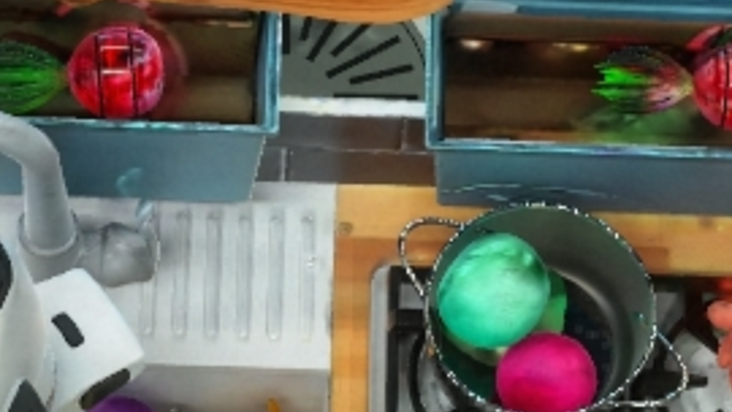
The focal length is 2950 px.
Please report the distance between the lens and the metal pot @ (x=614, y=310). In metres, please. 1.70 meters
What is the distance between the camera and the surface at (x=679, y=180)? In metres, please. 1.65 meters
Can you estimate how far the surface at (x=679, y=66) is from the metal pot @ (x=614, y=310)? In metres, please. 0.15 meters
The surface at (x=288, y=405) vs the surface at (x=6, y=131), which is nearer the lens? the surface at (x=6, y=131)
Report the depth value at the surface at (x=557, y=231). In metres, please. 1.68 meters
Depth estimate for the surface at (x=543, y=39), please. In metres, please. 1.66 meters
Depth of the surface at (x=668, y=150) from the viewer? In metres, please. 1.61 meters
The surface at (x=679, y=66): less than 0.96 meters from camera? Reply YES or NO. NO
